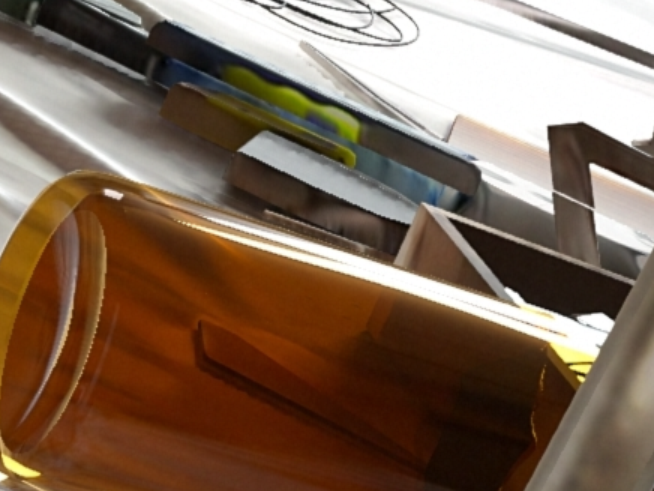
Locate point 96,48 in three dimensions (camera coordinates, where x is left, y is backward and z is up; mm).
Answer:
(75, -1306, 64)

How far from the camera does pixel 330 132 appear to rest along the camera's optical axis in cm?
130.0

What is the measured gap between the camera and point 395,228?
122.1cm

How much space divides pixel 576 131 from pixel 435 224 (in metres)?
0.09

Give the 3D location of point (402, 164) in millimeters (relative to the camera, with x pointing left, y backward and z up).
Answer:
(-24, -1274, 26)

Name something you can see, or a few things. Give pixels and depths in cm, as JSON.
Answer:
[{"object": "brush", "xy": [302, 176], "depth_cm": 122.1}]

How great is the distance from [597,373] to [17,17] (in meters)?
0.52

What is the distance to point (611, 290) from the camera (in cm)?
114.6

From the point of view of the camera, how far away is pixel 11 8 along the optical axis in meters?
1.30

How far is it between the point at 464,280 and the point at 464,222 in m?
0.04

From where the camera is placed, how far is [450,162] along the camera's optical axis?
127.3 cm

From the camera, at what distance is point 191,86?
4.178ft

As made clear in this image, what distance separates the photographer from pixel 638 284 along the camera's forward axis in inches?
32.45

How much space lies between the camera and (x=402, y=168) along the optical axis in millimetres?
1301
